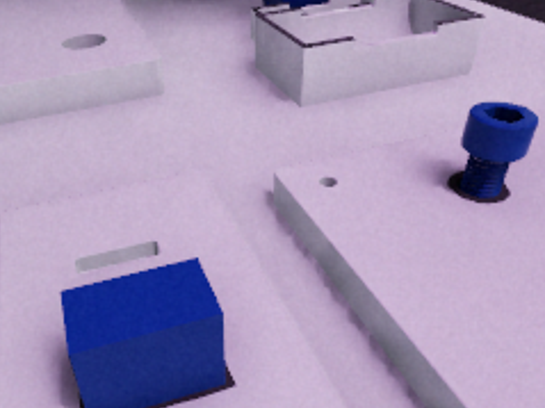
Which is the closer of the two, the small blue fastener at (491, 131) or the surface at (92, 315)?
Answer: The surface at (92, 315).
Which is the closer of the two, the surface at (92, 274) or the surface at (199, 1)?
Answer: The surface at (92, 274).
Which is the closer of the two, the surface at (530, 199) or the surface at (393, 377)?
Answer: The surface at (393, 377).
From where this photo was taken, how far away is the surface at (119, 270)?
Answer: 98 mm.
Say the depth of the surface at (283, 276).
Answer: 111 mm.
